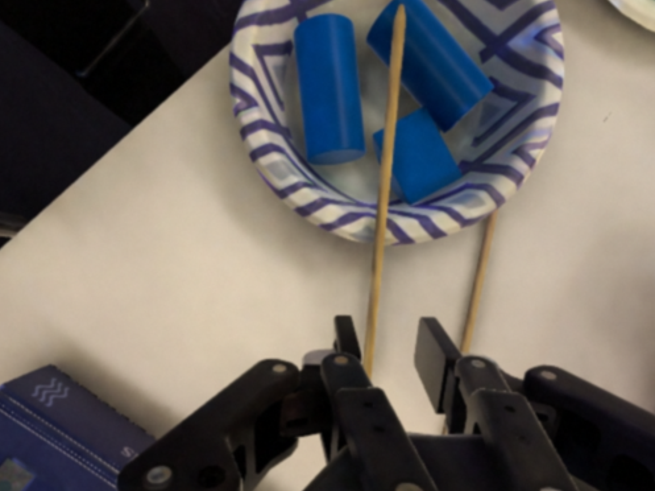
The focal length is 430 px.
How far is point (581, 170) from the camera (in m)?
0.231
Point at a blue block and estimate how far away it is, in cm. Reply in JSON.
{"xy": [425, 156], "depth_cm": 21.0}
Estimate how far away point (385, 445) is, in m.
0.085
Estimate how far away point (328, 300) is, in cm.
23.8
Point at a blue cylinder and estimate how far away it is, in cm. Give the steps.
Position in the image: (331, 99)
Opposite edges: (299, 92), (359, 86)
Span in the image = √((359 - 299)² + (92 - 86)²) = 60 px
True span ≈ 2.9 cm
Depth = focal length × true span / span in the image = 430 × 2.9 / 60 = 20.8 cm
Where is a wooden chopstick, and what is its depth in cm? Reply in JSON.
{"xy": [396, 42], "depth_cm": 16.4}
